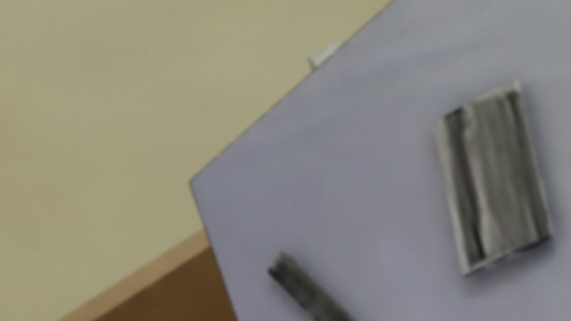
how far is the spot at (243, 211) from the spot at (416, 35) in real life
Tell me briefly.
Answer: Straight line: 10.1 cm.
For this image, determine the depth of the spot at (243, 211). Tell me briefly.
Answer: About 65.6 cm.
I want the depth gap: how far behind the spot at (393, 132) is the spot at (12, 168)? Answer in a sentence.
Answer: My estimate is 103.7 cm.
